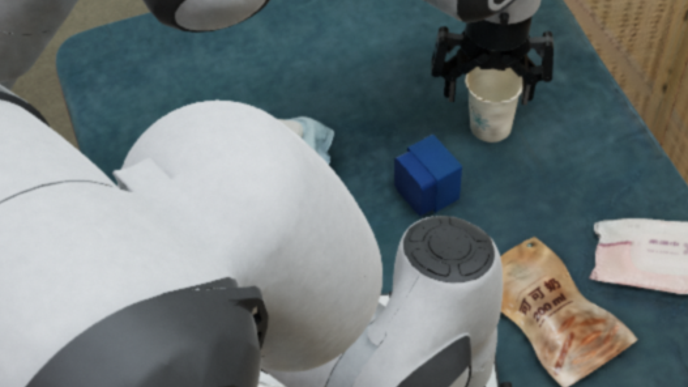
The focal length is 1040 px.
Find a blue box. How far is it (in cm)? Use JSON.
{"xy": [432, 186], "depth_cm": 124.6}
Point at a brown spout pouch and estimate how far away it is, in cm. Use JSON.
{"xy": [556, 301], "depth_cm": 121.2}
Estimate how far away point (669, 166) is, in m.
1.35
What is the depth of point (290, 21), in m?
1.46
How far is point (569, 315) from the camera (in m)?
1.20
